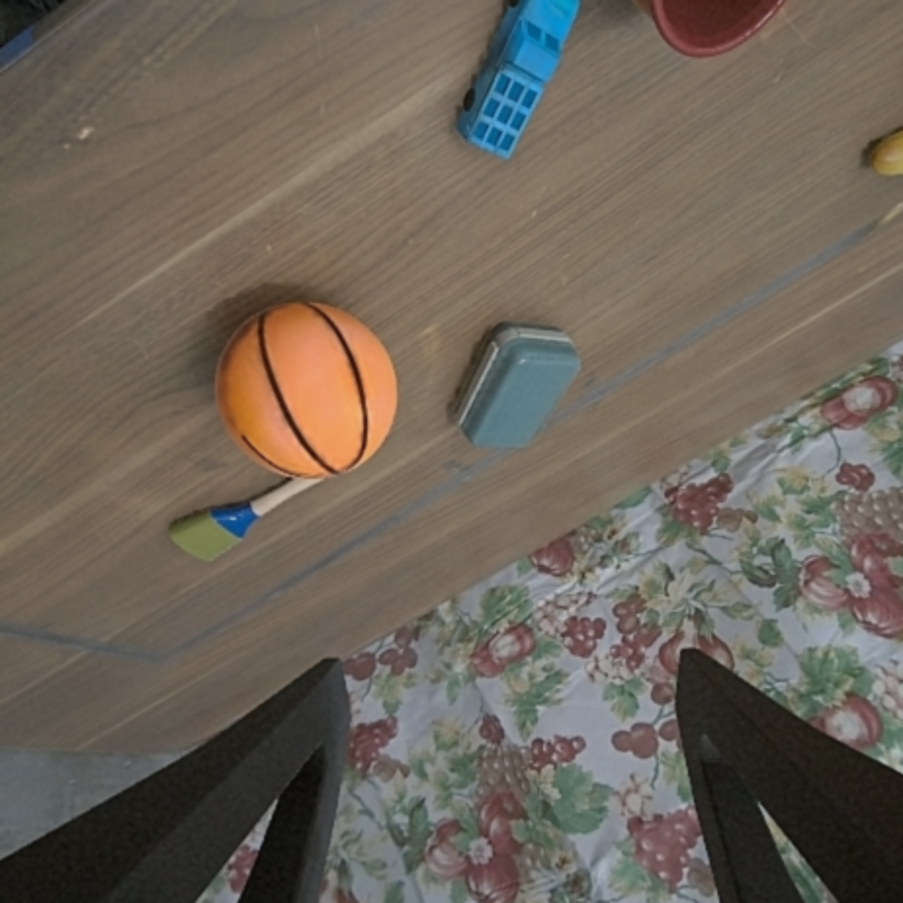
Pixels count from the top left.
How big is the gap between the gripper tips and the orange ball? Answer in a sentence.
I estimate 29.7 cm.
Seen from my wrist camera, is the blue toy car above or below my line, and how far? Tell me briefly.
Around 14.2 cm up, I think.
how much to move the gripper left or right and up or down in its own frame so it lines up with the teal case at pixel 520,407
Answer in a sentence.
The sideways and vertical offset from the gripper's axis to the teal case at pixel 520,407 is 1.3 cm right and 8.6 cm down.
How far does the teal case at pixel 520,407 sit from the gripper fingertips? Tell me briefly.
44.6 cm.
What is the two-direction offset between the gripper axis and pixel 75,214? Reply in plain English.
Needs 23.3 cm left and 7.0 cm up to point at pixel 75,214.
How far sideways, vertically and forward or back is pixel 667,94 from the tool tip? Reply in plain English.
10.7 cm right, 14.0 cm up and 41.1 cm forward in the gripper frame.
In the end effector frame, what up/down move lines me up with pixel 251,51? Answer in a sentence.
It's 14.3 cm up.
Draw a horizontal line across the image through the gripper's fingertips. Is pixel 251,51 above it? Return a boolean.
True.
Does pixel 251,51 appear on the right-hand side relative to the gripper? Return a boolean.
false
